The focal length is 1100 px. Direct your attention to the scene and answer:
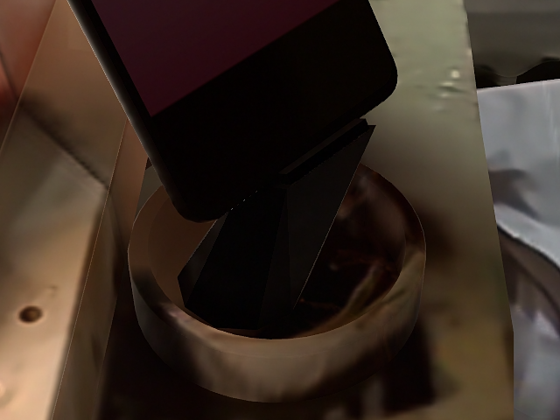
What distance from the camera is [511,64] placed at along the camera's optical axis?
1.348 metres

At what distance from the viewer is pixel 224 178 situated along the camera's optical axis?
259 millimetres

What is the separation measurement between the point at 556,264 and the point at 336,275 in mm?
264

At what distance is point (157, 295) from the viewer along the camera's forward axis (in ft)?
1.026

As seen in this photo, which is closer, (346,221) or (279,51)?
(279,51)

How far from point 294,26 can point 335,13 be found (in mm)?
14

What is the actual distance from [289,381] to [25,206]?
0.282 feet

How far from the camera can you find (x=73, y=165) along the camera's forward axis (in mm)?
296

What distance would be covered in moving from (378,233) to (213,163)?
0.110 metres

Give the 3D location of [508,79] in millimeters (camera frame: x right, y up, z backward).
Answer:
(314, 179, -1509)

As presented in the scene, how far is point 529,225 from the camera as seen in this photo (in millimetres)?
610

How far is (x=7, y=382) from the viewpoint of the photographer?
0.797 ft

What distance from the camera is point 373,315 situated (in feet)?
1.006

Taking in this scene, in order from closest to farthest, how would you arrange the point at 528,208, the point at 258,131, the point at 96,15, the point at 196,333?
1. the point at 96,15
2. the point at 258,131
3. the point at 196,333
4. the point at 528,208

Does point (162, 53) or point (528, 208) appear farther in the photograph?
point (528, 208)

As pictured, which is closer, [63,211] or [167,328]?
[63,211]

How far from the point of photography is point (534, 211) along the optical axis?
0.617 meters

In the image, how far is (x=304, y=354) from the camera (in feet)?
0.976

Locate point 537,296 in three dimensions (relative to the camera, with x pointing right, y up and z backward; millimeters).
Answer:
(131, -44, -561)

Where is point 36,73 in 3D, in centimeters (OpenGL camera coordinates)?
(-7.3, 4.1, -32.8)

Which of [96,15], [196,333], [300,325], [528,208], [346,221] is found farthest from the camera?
[528,208]

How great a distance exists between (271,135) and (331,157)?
1.6 centimetres

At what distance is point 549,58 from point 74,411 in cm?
117.6
